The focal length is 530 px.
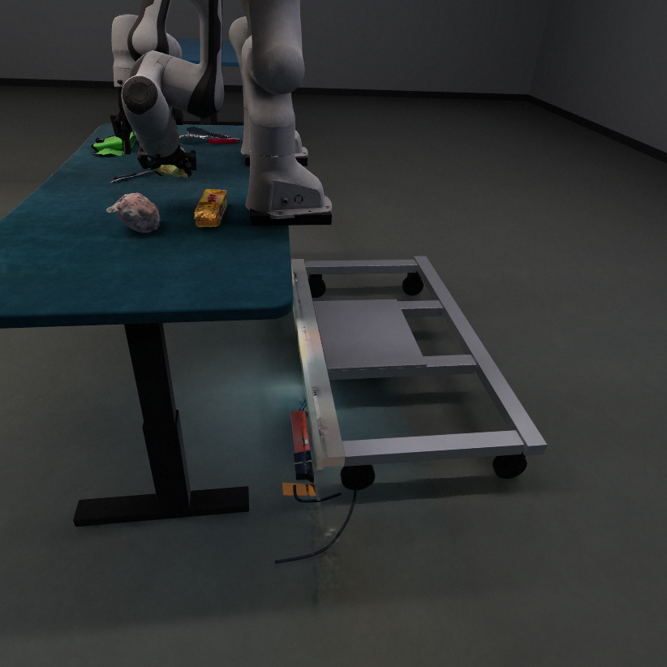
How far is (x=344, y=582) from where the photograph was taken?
131.0cm

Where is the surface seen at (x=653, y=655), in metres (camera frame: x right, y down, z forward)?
(0.734, 0.739, 1.203)

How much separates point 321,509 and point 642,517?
3.049ft

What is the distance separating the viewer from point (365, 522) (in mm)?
1459

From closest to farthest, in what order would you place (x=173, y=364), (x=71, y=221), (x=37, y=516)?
1. (x=71, y=221)
2. (x=37, y=516)
3. (x=173, y=364)

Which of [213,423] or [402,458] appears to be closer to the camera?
[402,458]

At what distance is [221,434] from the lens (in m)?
1.712

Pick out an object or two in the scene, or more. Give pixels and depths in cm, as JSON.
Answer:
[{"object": "yellow snack packet", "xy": [209, 214], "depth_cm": 127.1}]

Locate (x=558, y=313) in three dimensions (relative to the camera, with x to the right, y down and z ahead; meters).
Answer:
(1.055, -0.091, 2.484)

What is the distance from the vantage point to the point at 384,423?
1795 millimetres

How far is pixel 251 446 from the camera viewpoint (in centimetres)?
167.5

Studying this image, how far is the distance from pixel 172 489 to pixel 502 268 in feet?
6.996

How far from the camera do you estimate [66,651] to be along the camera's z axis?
44.93 inches

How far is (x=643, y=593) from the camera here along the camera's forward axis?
132.8 cm

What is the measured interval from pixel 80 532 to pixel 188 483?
0.301 meters

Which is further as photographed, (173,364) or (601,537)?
(173,364)

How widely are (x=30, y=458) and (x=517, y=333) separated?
190.8 centimetres

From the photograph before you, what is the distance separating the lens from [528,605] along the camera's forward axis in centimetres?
128.5
